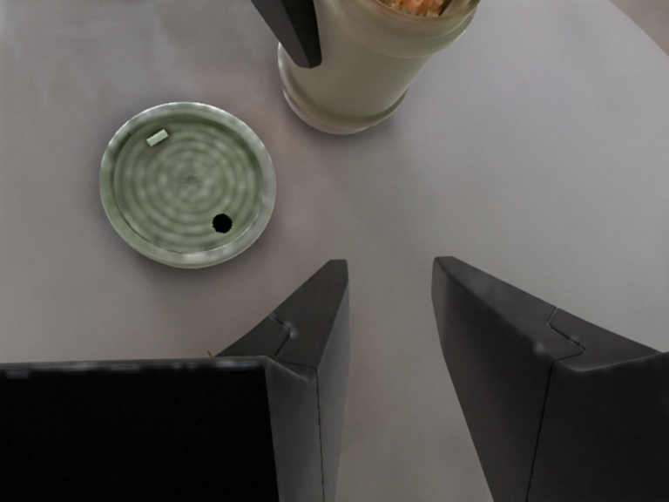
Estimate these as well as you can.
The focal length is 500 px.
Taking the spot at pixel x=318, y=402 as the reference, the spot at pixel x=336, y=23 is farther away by 6.5 cm.
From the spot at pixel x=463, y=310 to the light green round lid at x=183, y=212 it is 9.3 cm.
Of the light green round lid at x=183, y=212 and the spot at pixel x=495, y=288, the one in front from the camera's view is the spot at pixel x=495, y=288.
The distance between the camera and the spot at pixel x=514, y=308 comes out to 7.7 cm.
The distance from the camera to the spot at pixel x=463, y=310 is 8.8 cm.
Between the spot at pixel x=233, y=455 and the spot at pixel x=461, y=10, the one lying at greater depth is the spot at pixel x=461, y=10.
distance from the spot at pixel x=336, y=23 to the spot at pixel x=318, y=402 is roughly 10.1 cm
